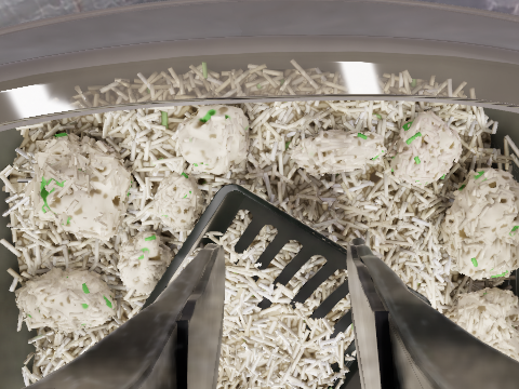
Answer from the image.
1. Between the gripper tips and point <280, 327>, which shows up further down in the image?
Point <280, 327>.
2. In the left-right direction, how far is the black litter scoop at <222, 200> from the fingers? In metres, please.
Left by 0.025 metres.
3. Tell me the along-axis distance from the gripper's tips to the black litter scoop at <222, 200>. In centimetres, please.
3.8 centimetres.
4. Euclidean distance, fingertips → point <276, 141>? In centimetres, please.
7.5 centimetres.
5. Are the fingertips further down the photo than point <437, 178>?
Yes.
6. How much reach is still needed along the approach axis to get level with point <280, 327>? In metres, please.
0.016 metres.
